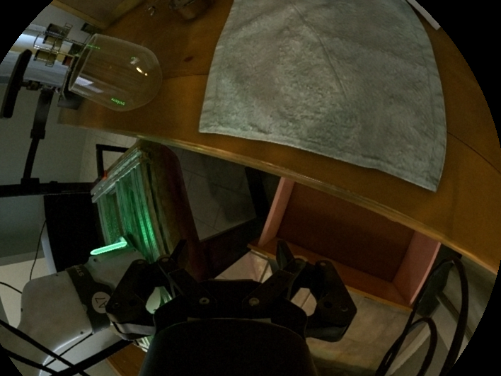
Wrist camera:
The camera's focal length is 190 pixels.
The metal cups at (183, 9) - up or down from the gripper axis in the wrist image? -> up
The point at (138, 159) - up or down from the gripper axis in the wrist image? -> up
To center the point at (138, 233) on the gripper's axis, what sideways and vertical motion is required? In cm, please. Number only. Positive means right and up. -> [-20.3, -6.9]
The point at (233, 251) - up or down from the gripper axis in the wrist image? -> down
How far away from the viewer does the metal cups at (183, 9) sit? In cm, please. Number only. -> 14.8
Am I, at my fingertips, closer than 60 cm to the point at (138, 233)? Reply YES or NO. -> YES
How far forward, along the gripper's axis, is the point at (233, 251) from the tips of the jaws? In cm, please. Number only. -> 30.7
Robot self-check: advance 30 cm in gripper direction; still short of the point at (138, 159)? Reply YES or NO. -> NO
